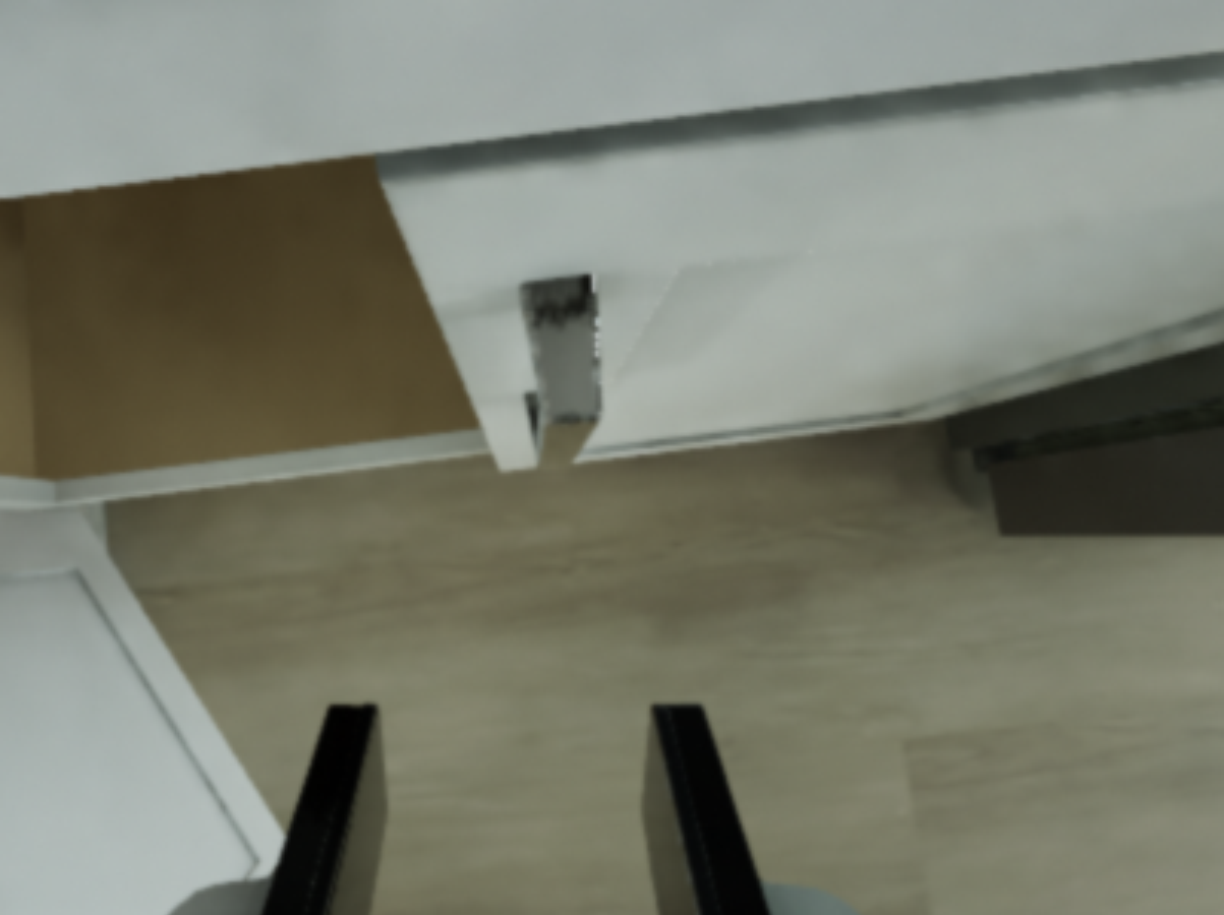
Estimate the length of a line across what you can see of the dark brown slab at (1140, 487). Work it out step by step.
Actual size ≈ 7.1 cm
Edges: (1140, 439), (1140, 539)
Apparent size = 539 - 439 = 100 px
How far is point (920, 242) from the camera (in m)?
0.190
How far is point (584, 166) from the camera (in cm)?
11.3
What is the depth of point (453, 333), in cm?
19.8
